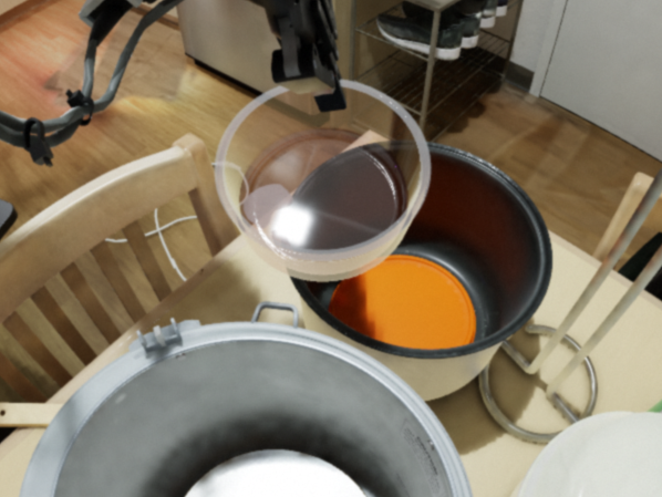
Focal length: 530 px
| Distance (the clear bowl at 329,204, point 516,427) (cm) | 28.6 |
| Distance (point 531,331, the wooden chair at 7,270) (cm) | 57.1 |
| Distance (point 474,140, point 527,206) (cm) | 153.0 |
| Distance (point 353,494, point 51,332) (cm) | 132.0 |
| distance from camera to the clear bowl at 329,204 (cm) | 41.9 |
